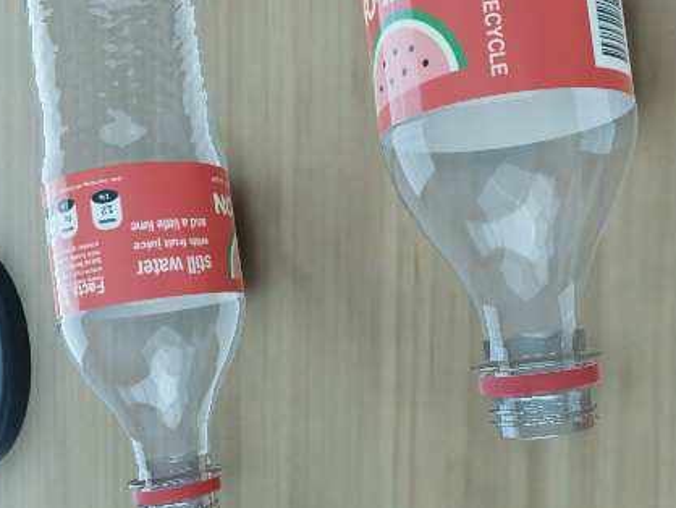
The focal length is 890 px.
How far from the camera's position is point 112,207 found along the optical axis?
29.3 cm

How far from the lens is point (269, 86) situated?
0.327 m

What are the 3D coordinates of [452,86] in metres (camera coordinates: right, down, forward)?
(0.025, -0.037, 0.195)

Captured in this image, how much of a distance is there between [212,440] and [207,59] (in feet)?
0.487

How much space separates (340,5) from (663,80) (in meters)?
0.120

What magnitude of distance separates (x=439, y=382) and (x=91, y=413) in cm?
19.6

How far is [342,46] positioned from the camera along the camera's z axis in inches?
11.90

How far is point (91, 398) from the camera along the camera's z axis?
0.408m

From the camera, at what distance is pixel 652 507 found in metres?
0.230

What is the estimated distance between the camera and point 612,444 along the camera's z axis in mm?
238

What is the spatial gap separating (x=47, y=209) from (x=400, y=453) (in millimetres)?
143

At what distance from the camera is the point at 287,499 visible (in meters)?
0.324

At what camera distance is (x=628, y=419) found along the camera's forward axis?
0.234m

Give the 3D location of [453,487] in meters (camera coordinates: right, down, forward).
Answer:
(0.036, 0.073, 0.274)

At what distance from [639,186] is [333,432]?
138mm

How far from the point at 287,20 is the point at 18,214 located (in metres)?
0.197

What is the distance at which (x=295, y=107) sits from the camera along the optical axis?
1.043ft

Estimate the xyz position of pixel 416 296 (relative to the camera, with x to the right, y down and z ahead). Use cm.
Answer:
(2.5, 1.4, 28.3)
